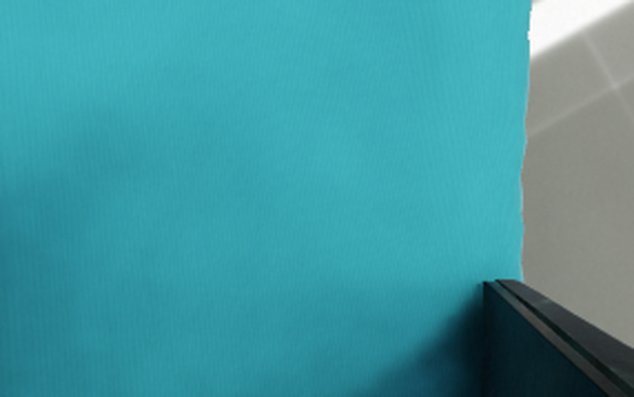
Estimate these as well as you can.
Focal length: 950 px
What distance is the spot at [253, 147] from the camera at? 14.2 centimetres.
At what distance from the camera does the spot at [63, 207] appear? 13.6 centimetres.
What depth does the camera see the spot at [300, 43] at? 14.2 centimetres.
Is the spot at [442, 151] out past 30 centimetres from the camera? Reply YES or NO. NO.
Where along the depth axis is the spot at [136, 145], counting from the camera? 13.8 centimetres.
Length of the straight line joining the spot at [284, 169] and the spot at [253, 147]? 0.6 centimetres.
